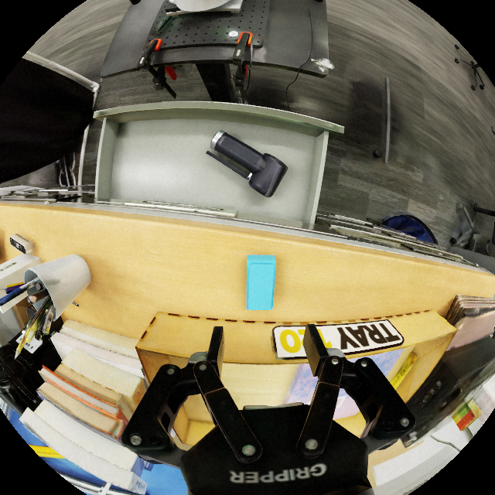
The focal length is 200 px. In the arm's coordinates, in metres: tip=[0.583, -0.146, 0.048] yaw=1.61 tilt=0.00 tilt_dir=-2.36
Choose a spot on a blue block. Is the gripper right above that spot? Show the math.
Blue block: pixel (255, 298)
Spot straight below the gripper: (260, 287)
Error right in the picture ≈ -0.006 m
Error up in the picture ≈ -0.013 m
Picture right, in the arm's axes = (cos(yaw), sin(yaw)) = (cos(1.61), sin(1.61)) = (-0.039, 0.999)
Picture up, in the arm's axes = (-sin(yaw), cos(yaw)) = (-0.999, -0.039)
Move = error right × picture right + error up × picture up = -0.006 × (-0.039, 0.999) + (-0.013) × (-0.999, -0.039) = (0.013, -0.005) m
Goal = tip + move = (0.583, -0.146) + (0.013, -0.005) = (0.596, -0.151) m
Length of the move = √(0.013² + (-0.005)²) = 0.014 m
Lined up (within 0.02 m)? 0.014 < 0.02, so yes
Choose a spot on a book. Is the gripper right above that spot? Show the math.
Book: pixel (104, 343)
Spot straight below the gripper: (260, 287)
Error right in the picture ≈ -0.258 m
Error up in the picture ≈ -0.122 m
Picture right, in the arm's axes = (cos(yaw), sin(yaw)) = (cos(1.61), sin(1.61)) = (-0.039, 0.999)
Picture up, in the arm's axes = (-sin(yaw), cos(yaw)) = (-0.999, -0.039)
Move = error right × picture right + error up × picture up = -0.258 × (-0.039, 0.999) + (-0.122) × (-0.999, -0.039) = (0.132, -0.253) m
Goal = tip + move = (0.583, -0.146) + (0.132, -0.253) = (0.715, -0.399) m
Length of the move = √(0.132² + (-0.253)²) = 0.285 m
Lined up (within 0.02 m)? 0.285 ≥ 0.02, so no
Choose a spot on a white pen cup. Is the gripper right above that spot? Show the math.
White pen cup: pixel (66, 279)
Spot straight below the gripper: (260, 287)
Error right in the picture ≈ -0.251 m
Error up in the picture ≈ 0.014 m
Picture right, in the arm's axes = (cos(yaw), sin(yaw)) = (cos(1.61), sin(1.61)) = (-0.039, 0.999)
Picture up, in the arm's axes = (-sin(yaw), cos(yaw)) = (-0.999, -0.039)
Move = error right × picture right + error up × picture up = -0.251 × (-0.039, 0.999) + 0.014 × (-0.999, -0.039) = (-0.004, -0.251) m
Goal = tip + move = (0.583, -0.146) + (-0.004, -0.251) = (0.579, -0.397) m
Length of the move = √((-0.004)² + (-0.251)²) = 0.251 m
Lined up (within 0.02 m)? 0.251 ≥ 0.02, so no
